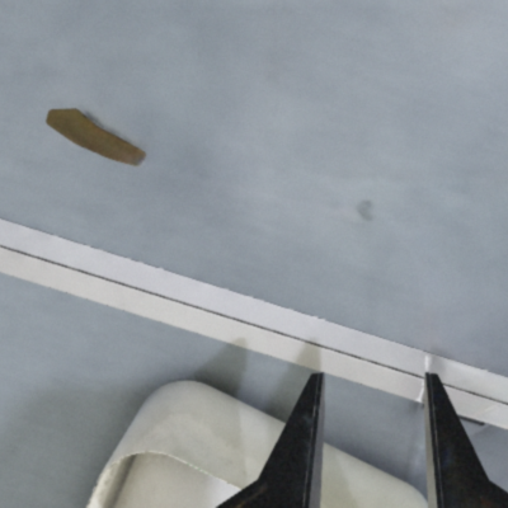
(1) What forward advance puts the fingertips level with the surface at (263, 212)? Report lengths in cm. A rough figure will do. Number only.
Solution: 8
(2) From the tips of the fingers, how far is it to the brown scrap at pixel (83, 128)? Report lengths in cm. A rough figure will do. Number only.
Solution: 11
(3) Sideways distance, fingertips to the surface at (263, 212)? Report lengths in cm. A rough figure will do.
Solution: left: 3
